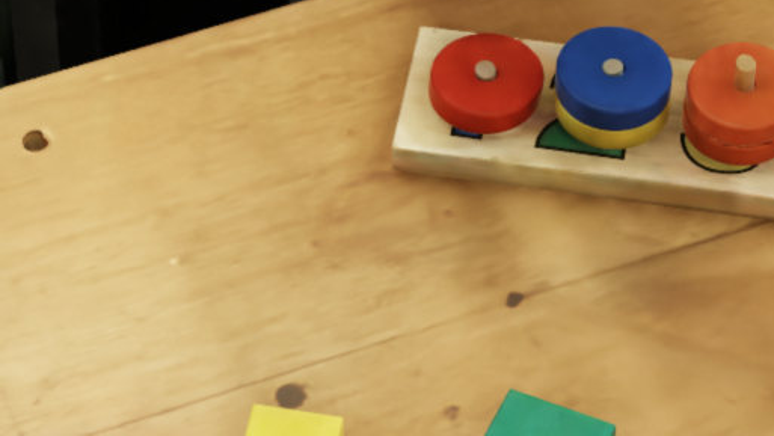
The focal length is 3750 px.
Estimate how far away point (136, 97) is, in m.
1.206
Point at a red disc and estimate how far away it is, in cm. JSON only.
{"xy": [510, 91], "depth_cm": 118.4}
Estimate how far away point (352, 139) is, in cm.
119.7
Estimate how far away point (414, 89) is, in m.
1.196
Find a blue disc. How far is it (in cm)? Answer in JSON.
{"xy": [629, 92], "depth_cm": 117.1}
